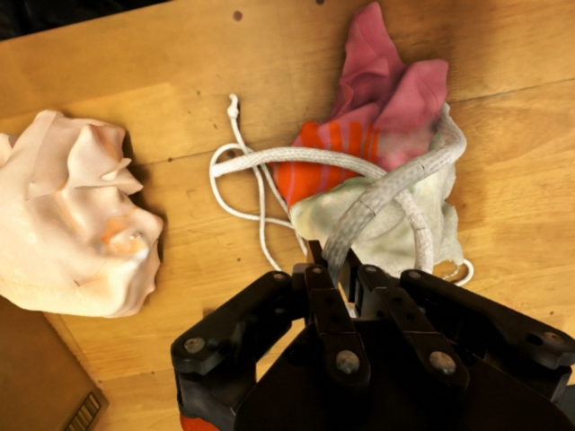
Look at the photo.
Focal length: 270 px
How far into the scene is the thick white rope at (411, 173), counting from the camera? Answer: about 13.5 centimeters
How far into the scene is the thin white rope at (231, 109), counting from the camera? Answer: about 26.8 centimeters
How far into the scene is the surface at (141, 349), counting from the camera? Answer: about 39.5 centimeters
